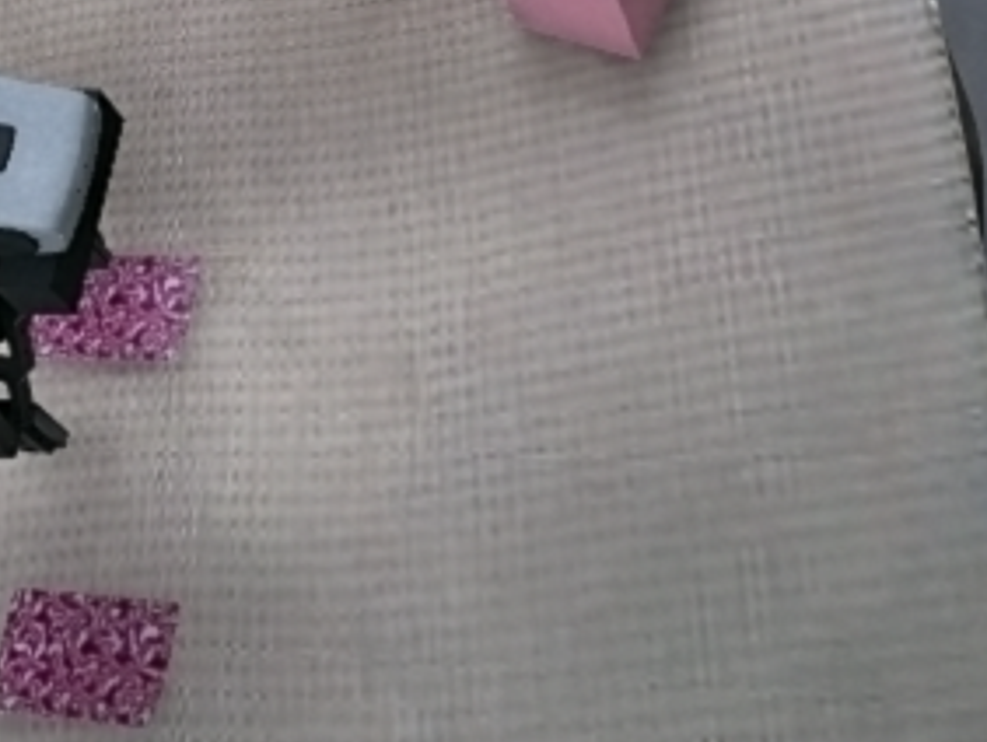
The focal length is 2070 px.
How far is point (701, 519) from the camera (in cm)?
88.8
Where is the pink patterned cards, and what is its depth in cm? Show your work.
Pixel: (61, 680)
Endpoints: (74, 720), (88, 595)
Apparent size = √((88 - 74)² + (720 - 595)²) = 126 px
True size ≈ 5.7 cm
Distance from the camera = focal length · true size / apparent size = 2070 · 5.7 / 126 = 93.6 cm
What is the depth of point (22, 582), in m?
0.984
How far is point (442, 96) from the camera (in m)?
1.047
